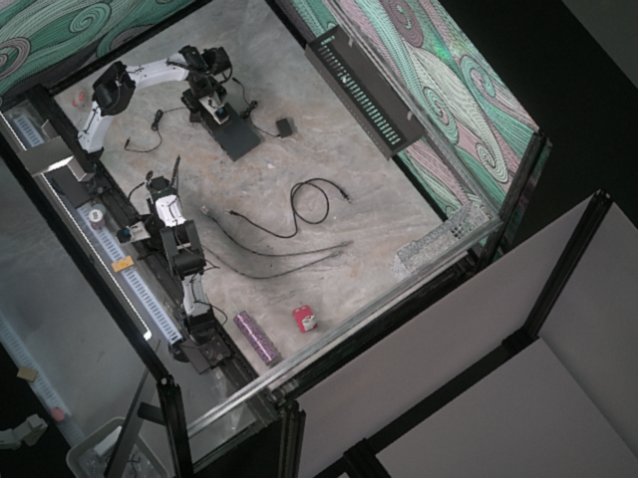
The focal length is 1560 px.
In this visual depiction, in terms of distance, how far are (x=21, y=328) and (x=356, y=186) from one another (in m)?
1.040

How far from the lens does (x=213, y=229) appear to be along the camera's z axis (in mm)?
4479

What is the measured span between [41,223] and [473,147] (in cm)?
127.6

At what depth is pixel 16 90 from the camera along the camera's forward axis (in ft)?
14.995

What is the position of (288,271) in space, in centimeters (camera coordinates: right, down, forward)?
(-8.7, 9.2, 443.6)

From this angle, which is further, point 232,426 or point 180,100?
point 180,100

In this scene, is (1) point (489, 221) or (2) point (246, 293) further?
(2) point (246, 293)

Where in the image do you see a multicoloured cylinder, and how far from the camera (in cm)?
[245,324], 433.4 cm

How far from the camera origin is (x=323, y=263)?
4455mm

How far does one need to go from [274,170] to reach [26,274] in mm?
773

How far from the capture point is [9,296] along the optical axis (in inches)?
172.38

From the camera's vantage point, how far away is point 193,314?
4.191 m

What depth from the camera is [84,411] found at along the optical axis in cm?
426.9

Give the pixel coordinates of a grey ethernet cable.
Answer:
(351,241)

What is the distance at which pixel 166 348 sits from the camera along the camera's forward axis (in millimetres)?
4343

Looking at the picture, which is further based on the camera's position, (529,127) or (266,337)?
(266,337)

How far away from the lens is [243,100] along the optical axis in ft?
15.191

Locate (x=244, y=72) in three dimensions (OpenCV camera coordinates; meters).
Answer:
(-0.222, -0.500, 4.663)

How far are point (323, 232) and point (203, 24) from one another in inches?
30.01
